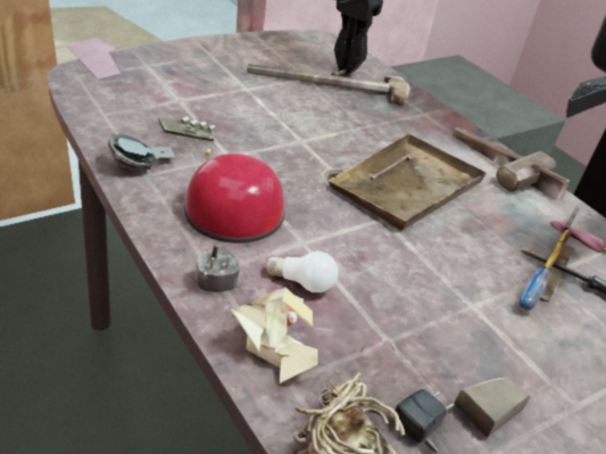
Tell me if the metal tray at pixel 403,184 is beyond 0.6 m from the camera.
yes
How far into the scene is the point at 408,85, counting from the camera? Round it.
1.4 m
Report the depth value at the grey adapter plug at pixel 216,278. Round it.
0.9 m
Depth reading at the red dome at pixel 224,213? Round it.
0.9 m
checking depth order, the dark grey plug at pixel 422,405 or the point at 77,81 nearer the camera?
the dark grey plug at pixel 422,405
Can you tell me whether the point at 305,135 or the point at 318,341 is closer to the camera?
the point at 318,341
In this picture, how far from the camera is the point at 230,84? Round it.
1.4 m
